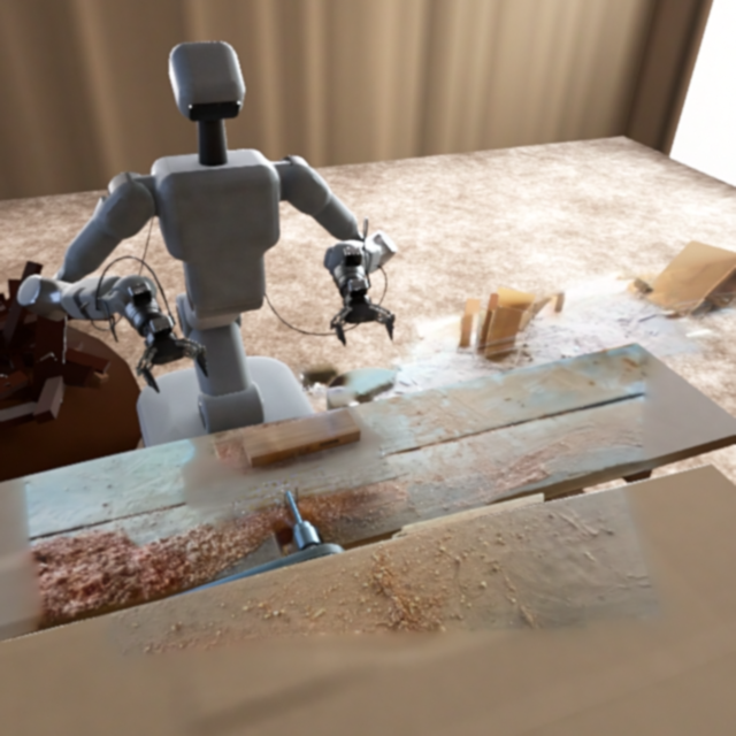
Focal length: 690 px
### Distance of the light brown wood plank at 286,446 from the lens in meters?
Around 1.42 m.

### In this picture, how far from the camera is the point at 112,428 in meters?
Around 2.61 m.

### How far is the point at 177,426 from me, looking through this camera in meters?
Around 2.28 m.

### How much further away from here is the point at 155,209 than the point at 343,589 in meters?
Around 0.61 m.

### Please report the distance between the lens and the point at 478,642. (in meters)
Around 1.00 m.

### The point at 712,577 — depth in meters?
Around 1.14 m.

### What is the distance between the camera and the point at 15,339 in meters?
Around 2.65 m.

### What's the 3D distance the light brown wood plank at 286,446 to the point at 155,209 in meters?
Around 0.70 m.

